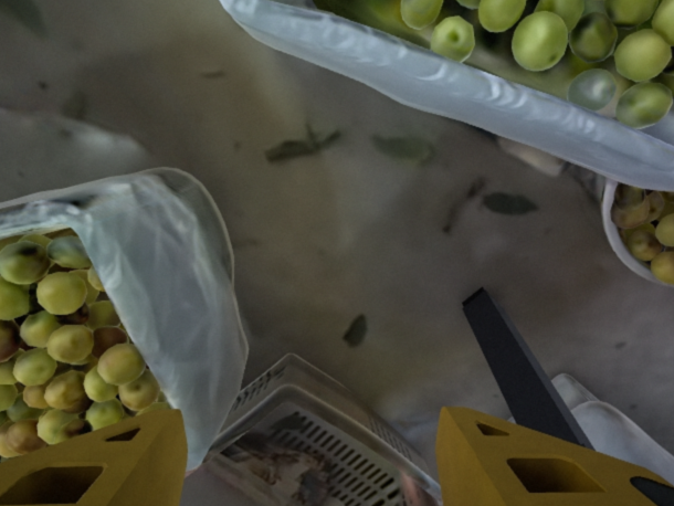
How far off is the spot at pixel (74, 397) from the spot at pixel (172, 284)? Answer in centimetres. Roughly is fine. 14 cm
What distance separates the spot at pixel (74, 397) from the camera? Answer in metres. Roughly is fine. 0.43 m
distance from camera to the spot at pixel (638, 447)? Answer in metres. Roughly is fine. 0.53 m
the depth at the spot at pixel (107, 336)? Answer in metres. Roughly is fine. 0.41 m
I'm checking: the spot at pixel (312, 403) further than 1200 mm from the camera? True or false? false
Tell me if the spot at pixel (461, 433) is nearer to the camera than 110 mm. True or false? true
